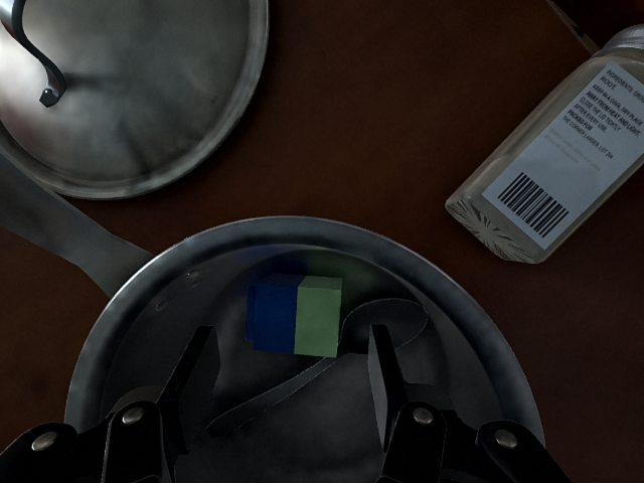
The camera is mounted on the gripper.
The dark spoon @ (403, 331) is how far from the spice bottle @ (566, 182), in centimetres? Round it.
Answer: 10 centimetres
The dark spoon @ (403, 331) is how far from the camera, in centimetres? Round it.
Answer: 17 centimetres
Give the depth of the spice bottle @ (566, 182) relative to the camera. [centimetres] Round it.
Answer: 13 centimetres
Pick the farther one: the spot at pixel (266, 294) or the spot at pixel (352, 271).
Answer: the spot at pixel (352, 271)
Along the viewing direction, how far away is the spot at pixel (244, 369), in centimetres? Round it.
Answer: 19 centimetres
